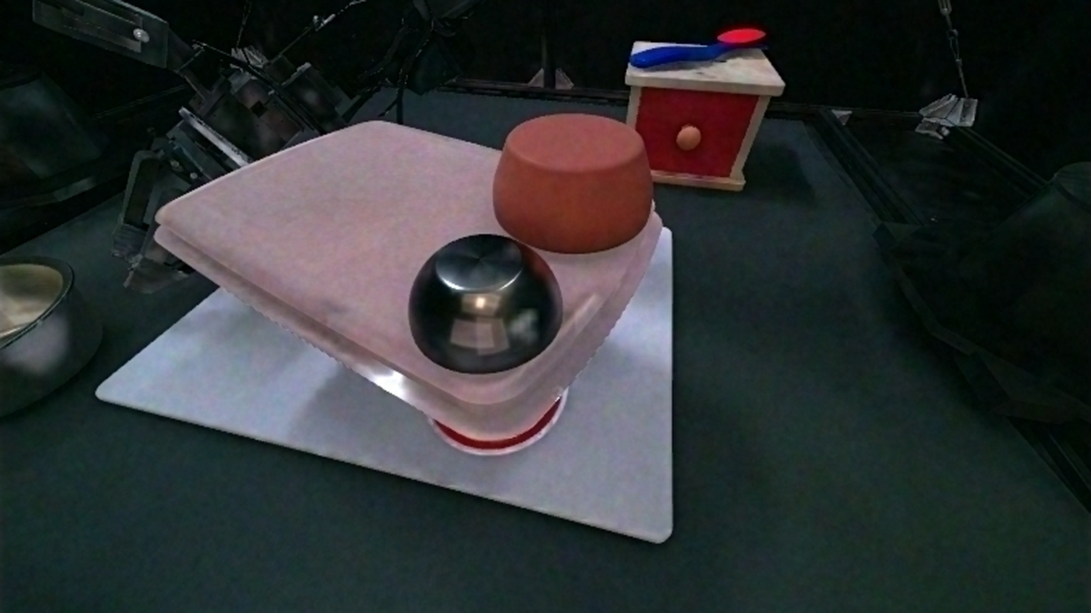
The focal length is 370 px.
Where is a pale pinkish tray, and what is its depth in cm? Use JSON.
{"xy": [388, 200], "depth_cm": 17.4}
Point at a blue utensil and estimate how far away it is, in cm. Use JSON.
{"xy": [644, 57], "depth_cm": 36.7}
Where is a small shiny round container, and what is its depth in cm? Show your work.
Pixel: (492, 285)
Edge pixels: (408, 304), (562, 304)
Span in the image = 562 - 408 = 154 px
Real span ≈ 4.6 cm
Distance = focal length * real span / span in the image = 370 * 4.6 / 154 = 11.1 cm
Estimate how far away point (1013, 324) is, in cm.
24.1
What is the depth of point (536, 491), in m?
0.193
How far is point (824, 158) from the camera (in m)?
0.486
